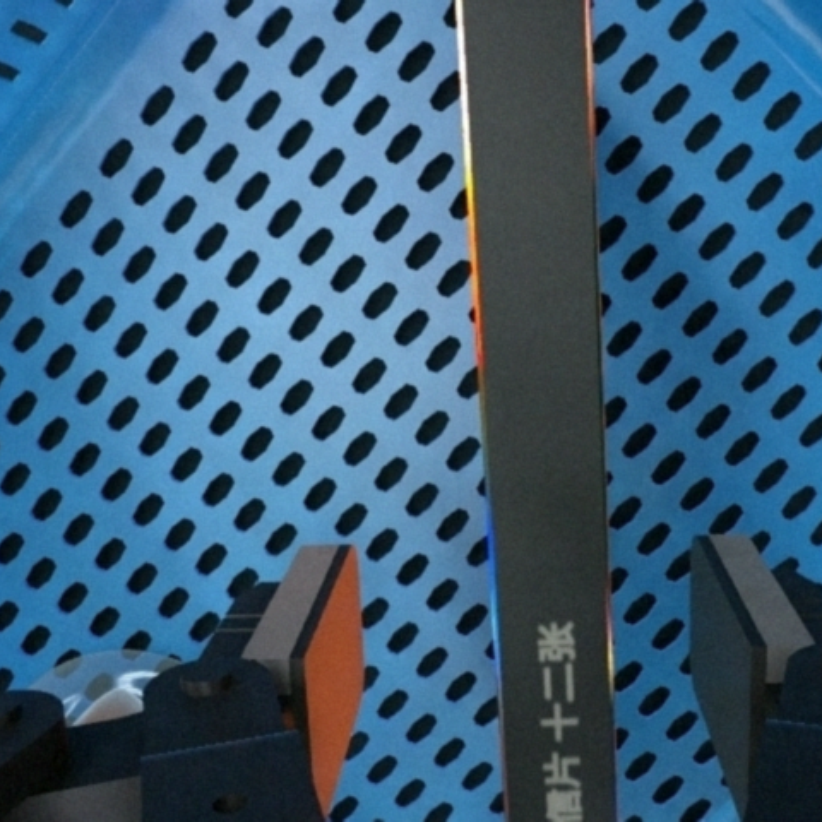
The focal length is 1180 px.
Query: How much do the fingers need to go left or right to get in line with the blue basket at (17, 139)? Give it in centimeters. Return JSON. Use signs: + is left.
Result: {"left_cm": 8.6}
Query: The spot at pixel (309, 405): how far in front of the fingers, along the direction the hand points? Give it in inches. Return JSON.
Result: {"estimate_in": 2.6}
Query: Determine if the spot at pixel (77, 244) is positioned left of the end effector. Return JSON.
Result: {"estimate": true}
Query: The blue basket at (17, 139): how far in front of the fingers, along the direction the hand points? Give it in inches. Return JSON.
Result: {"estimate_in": 2.5}
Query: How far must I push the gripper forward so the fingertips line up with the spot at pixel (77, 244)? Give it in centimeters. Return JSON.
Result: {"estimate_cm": 6.7}
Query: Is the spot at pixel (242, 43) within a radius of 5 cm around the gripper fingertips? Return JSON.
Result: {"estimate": false}
